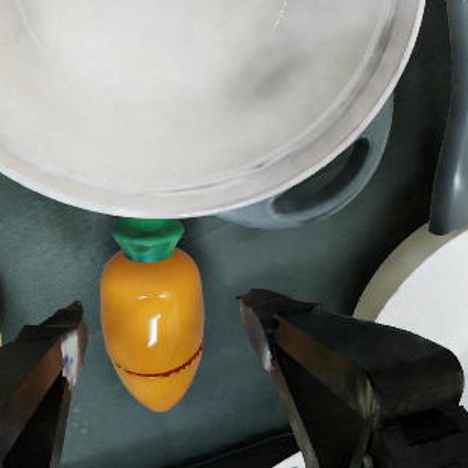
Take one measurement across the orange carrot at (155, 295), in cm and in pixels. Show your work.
Physical size ≈ 3.2 cm
Edge pixels: (100, 295), (202, 295)
Size in pixels = 202 − 100 = 102 px
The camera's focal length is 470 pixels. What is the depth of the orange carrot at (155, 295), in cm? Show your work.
Depth = focal length × physical size ÷ size in pixels = 470 × 3.2 ÷ 102 = 14.7 cm
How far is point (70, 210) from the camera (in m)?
0.162
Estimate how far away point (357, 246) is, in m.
0.178
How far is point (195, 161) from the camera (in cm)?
12.1
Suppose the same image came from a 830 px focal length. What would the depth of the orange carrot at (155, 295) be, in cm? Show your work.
Depth = focal length × physical size ÷ size in pixels = 830 × 3.2 ÷ 102 = 26.0 cm
